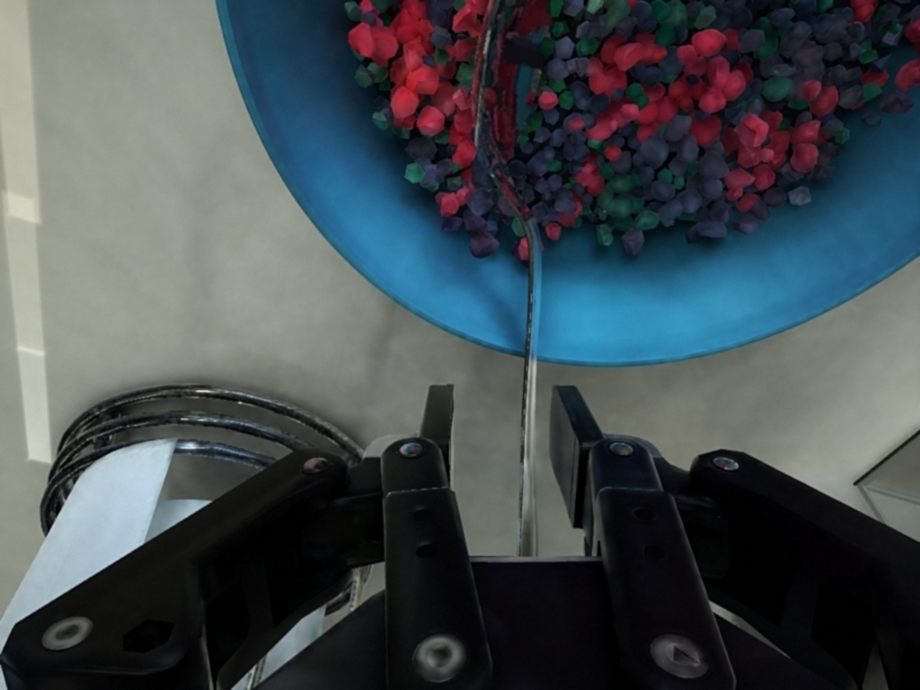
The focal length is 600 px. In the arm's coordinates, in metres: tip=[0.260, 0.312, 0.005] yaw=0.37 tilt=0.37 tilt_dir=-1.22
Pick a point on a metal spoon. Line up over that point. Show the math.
Metal spoon: pixel (526, 28)
Going straight down, the gripper lands at: (490, 270)
Error right in the image ≈ 0.005 m
Error up in the image ≈ 0.089 m
Image right, in the arm's axes = (cos(yaw), sin(yaw)) = (cos(0.37), sin(0.37)) = (0.932, 0.362)
Image up, in the arm's axes = (-sin(yaw), cos(yaw)) = (-0.362, 0.932)
Move = error right · image right + error up · image up = 0.005 · (0.932, 0.362) + 0.089 · (-0.362, 0.932) = (-0.028, 0.085) m
New position = tip + move = (0.260, 0.312) + (-0.028, 0.085) = (0.232, 0.397) m
Distance to move = √((-0.028)² + 0.085²) = 0.089 m
Lined up already (within 0.02 m)? 0.089 ≥ 0.02, so no
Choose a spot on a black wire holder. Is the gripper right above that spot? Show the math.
Black wire holder: pixel (63, 470)
Going straight down, the gripper lands at: (490, 270)
Error right in the image ≈ -0.182 m
Error up in the image ≈ -0.081 m
Image right, in the arm's axes = (cos(yaw), sin(yaw)) = (cos(0.37), sin(0.37)) = (0.932, 0.362)
Image up, in the arm's axes = (-sin(yaw), cos(yaw)) = (-0.362, 0.932)
Move = error right · image right + error up · image up = -0.182 · (0.932, 0.362) + (-0.081) · (-0.362, 0.932) = (-0.140, -0.141) m
New position = tip + move = (0.260, 0.312) + (-0.140, -0.141) = (0.120, 0.171) m
Distance to move = √((-0.140)² + (-0.141)²) = 0.199 m
Lined up (within 0.02 m)? 0.199 ≥ 0.02, so no
